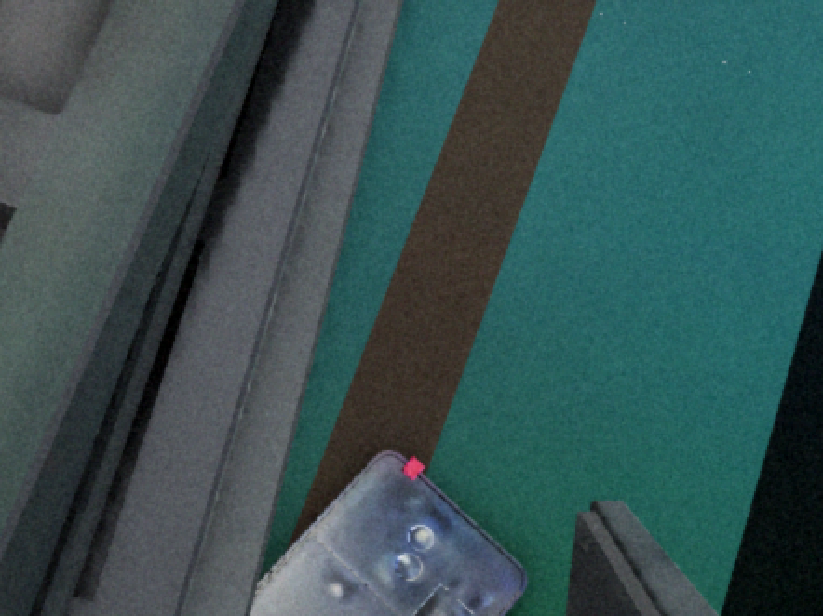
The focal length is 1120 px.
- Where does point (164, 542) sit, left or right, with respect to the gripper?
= left
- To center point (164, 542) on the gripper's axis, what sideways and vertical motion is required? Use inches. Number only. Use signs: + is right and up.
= (-0.8, -2.2)
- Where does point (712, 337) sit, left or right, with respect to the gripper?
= right
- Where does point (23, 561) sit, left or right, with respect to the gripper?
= left
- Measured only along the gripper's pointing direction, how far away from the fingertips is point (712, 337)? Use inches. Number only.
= 12.1
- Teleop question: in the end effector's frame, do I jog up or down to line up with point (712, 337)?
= down
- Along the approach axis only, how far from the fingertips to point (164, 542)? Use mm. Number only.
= 126
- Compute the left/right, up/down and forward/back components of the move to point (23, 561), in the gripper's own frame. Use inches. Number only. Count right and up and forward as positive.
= (-1.5, -0.9, 2.0)
